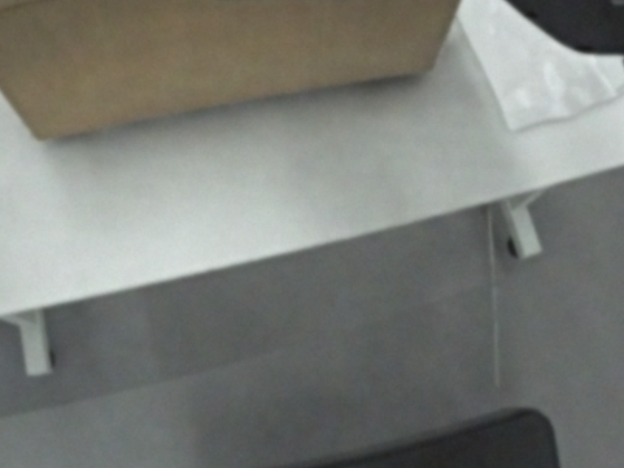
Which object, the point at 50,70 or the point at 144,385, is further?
the point at 144,385

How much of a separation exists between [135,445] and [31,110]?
34.45 inches

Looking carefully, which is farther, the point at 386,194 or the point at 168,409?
the point at 168,409

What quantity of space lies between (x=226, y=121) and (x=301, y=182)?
0.05 meters

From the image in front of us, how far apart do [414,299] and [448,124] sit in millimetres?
819

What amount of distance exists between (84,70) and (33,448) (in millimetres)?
965

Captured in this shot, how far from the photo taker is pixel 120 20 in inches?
8.15

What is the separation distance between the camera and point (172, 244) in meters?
0.27

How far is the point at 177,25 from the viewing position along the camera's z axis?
0.22m

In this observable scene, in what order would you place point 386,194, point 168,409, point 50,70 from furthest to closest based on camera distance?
point 168,409 → point 386,194 → point 50,70

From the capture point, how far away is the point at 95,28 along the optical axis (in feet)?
0.68

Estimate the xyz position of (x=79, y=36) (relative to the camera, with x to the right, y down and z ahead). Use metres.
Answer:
(-0.093, -0.081, 0.209)

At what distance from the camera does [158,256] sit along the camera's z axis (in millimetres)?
270

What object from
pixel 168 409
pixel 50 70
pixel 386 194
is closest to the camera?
pixel 50 70

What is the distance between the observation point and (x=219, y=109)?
0.29m

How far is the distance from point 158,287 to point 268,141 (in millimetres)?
821

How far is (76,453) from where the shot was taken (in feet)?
3.13

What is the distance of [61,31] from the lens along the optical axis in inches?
7.98

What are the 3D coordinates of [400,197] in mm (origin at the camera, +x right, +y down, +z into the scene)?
(45, -18, 288)

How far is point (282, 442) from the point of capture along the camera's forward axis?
39.35 inches

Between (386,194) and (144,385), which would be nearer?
(386,194)

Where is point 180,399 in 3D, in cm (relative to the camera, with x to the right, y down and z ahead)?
(-23.6, 30.6, 100.2)

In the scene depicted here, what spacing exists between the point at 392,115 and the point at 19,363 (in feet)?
3.18
